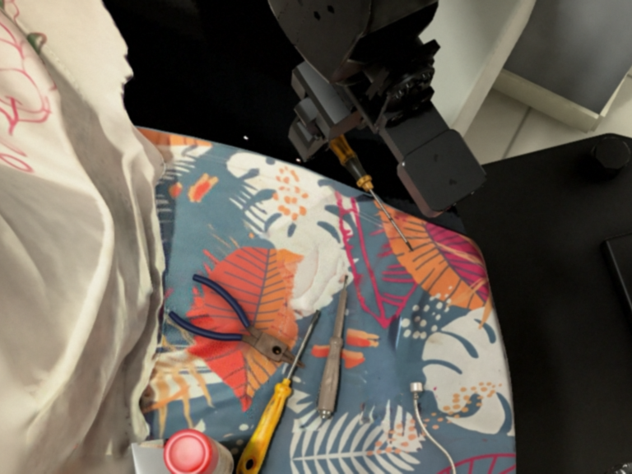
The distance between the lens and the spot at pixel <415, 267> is 84.5 centimetres.
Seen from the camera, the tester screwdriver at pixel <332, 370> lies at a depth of 80.5 centimetres.
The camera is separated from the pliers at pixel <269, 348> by 81.7 centimetres.
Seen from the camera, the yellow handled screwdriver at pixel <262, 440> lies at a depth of 78.9 centimetres.
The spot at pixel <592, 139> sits 139.7 centimetres from the camera.
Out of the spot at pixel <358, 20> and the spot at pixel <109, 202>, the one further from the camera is the spot at pixel <109, 202>.
